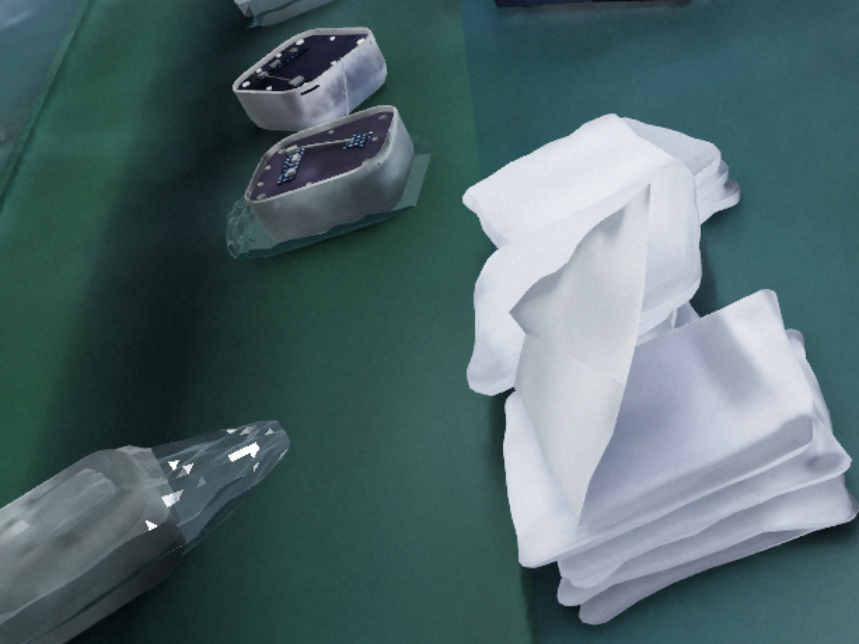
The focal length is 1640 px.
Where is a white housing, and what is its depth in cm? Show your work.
Position in the image: (355, 76)
Opposite edges: (246, 112), (378, 47)
Apparent span = √((378 - 246)² + (112 - 47)²) = 147 px
Physical span ≈ 11.3 cm
Distance = focal length × physical span / apparent span = 1640 × 11.3 / 147 = 126.1 cm
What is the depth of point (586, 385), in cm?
66.1
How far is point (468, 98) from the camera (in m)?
1.158
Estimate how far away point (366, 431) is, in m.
0.849
